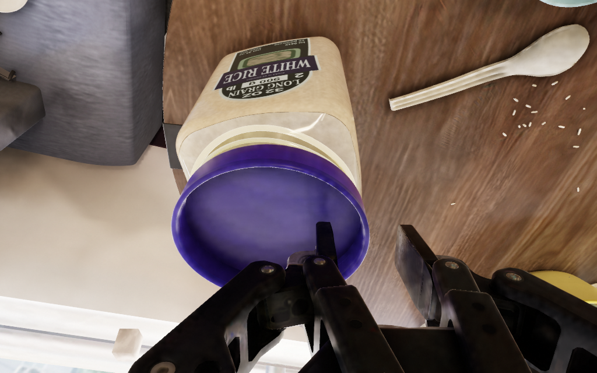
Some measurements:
To reach the spoon seen at <554, 51>, the hand has to go right.
To reach point <562, 23>, the hand has to go right.
To reach point <590, 186>, the hand has to go right.
